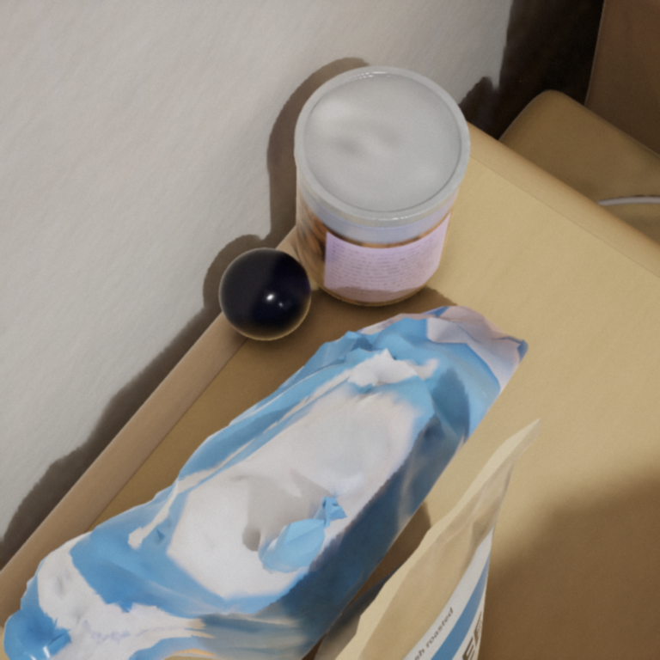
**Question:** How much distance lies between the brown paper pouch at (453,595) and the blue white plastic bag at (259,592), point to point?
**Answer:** 3.3 inches.

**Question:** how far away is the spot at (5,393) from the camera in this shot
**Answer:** 27.0 inches.

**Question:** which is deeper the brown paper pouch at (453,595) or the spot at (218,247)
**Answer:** The spot at (218,247).

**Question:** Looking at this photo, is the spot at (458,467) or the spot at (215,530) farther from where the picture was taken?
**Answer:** The spot at (458,467).

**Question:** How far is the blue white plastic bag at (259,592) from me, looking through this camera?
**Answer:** 24.1 inches.

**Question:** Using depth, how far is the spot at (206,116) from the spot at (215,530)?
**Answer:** 8.1 inches.

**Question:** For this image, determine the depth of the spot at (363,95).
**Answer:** 29.8 inches.

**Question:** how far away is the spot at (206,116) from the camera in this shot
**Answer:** 27.6 inches.

